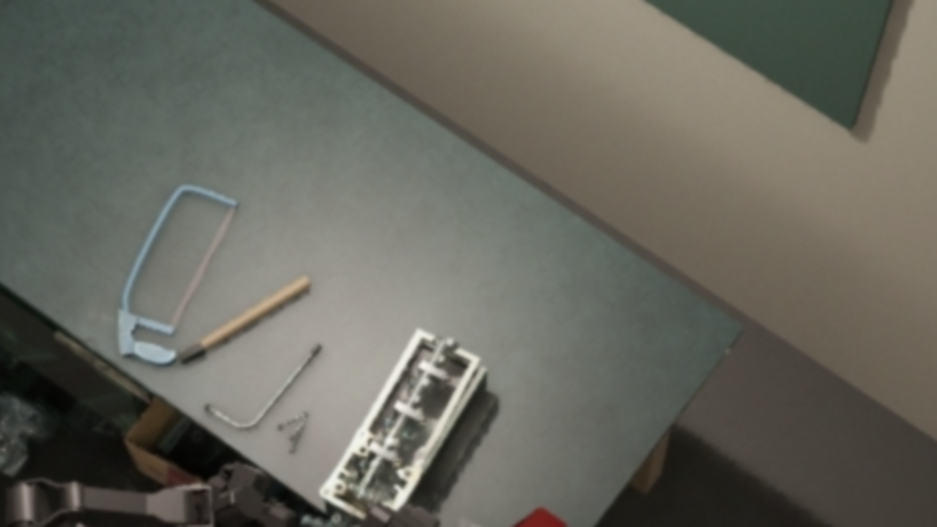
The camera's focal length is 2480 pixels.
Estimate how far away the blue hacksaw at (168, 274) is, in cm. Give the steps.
Physical size ≈ 12.3 cm
Edge pixels: (135, 261), (196, 286)
Size in the image = √((196 − 135)² + (286 − 261)²) = 66 px
Depth = focal length × physical size ÷ size in the image = 2480 × 12.3 ÷ 66 = 462.2 cm
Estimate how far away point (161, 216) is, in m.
4.632
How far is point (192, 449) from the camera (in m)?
5.075
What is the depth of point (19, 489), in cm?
401.2
